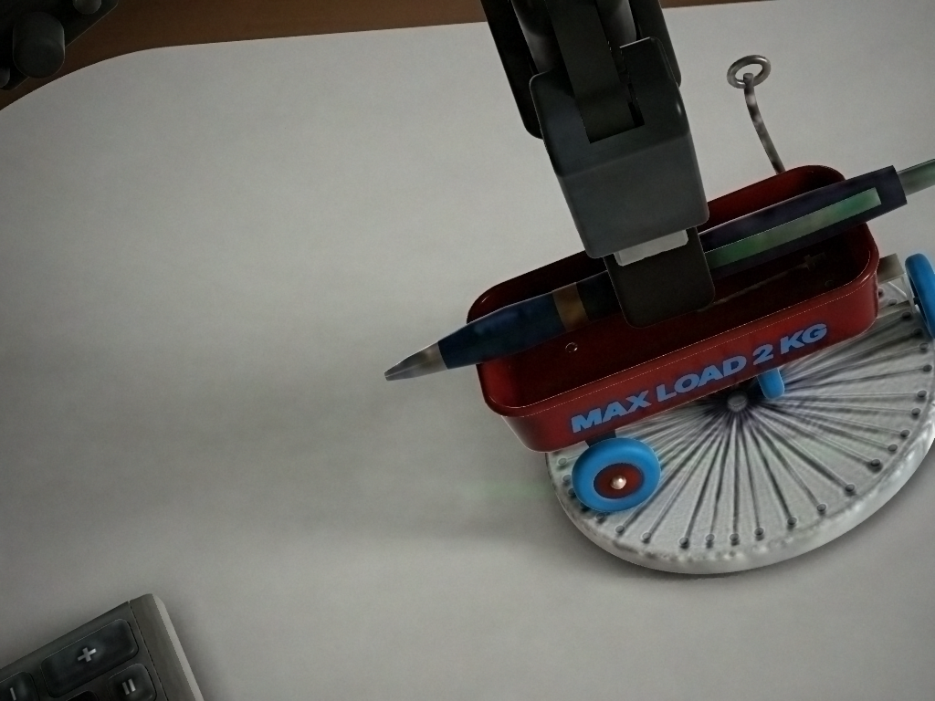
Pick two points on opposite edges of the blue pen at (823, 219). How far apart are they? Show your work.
Real size ~ 1.2 cm
Opposite edges: (812, 190), (830, 237)
Apparent size = sqrt((830 - 812)**2 + (237 - 190)**2) = 50 px
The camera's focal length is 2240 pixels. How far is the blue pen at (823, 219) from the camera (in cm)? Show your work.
Depth = focal length * real size / apparent size = 2240 * 1.2 / 50 = 53.8 cm
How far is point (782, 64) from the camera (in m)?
0.667
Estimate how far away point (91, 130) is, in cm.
77.9
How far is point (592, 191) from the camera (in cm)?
43.8
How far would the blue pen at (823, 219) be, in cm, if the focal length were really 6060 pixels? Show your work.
Depth = focal length * real size / apparent size = 6060 * 1.2 / 50 = 145.4 cm
